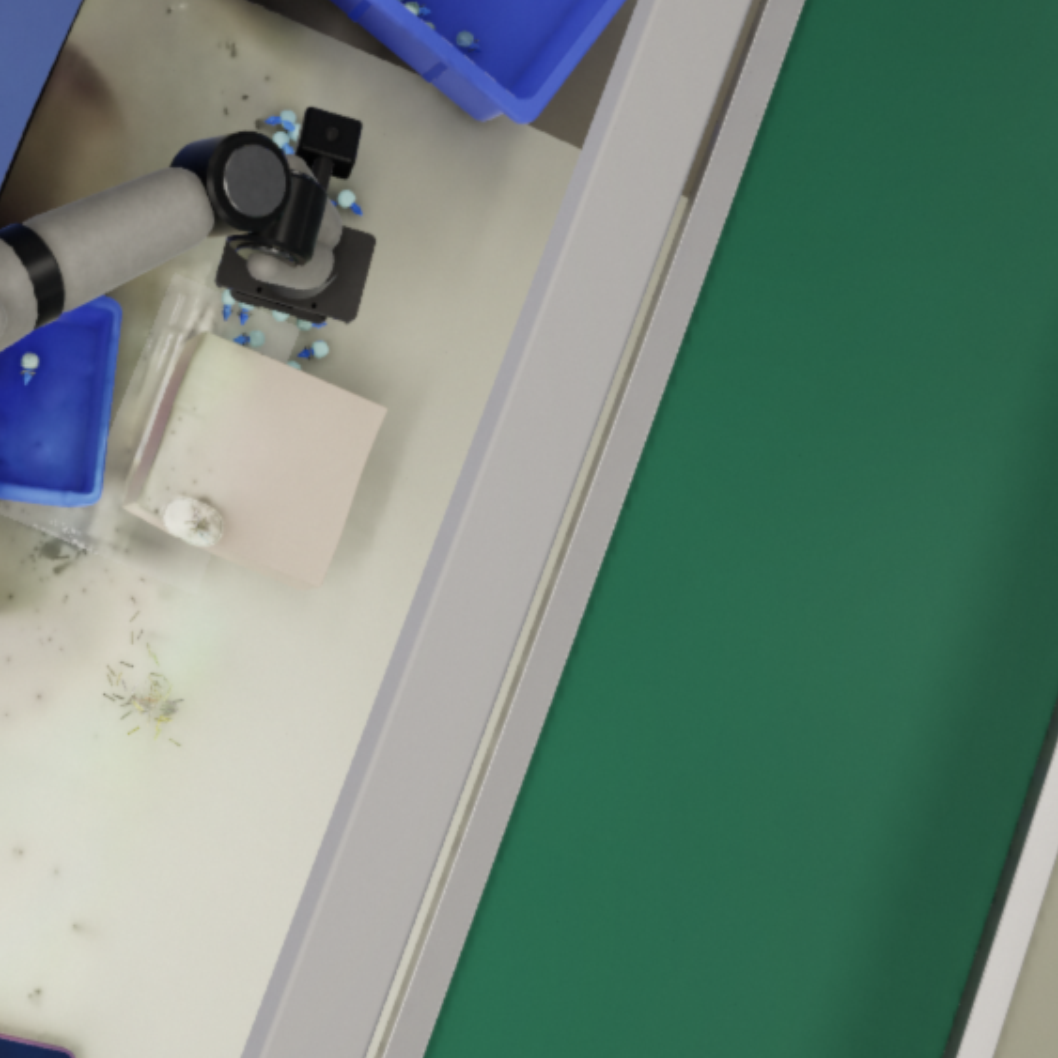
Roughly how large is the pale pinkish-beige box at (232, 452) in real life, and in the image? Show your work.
Actual span ≈ 15.8 cm
Endpoints: (154, 420), (352, 501)
Span in pixels = √((352 − 154)² + (501 − 420)²) = 214 px
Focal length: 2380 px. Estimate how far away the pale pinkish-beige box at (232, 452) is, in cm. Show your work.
Distance = focal length × actual span ÷ span in pixels = 2380 × 15.8 ÷ 214 = 175.7 cm
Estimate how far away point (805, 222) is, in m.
1.913
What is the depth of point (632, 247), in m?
1.077
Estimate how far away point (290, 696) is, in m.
1.782
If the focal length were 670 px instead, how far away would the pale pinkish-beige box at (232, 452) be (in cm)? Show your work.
Distance = focal length × actual span ÷ span in pixels = 670 × 15.8 ÷ 214 = 49.5 cm
